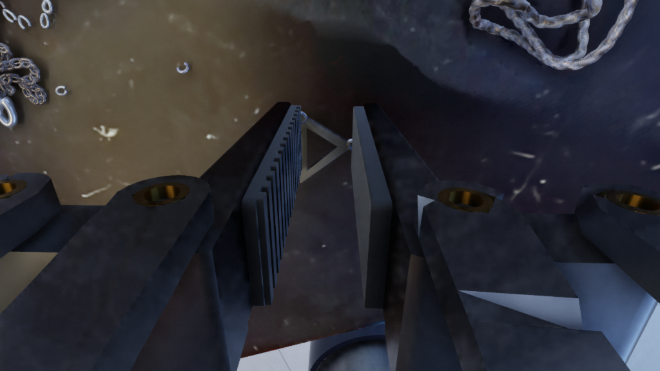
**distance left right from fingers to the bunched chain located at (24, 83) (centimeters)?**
That's 10.4cm to the left.

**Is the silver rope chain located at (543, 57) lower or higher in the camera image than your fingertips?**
In the camera image, the silver rope chain located at (543, 57) appears higher than the fingertips.

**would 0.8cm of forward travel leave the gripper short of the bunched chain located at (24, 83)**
yes

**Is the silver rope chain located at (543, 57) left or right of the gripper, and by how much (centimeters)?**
Best guess: 6.7cm to the right.

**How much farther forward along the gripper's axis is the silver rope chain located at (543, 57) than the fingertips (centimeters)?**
About 1.3cm, forward only.

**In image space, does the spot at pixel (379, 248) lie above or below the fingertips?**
The spot at pixel (379, 248) appears below the fingertips in the shot.

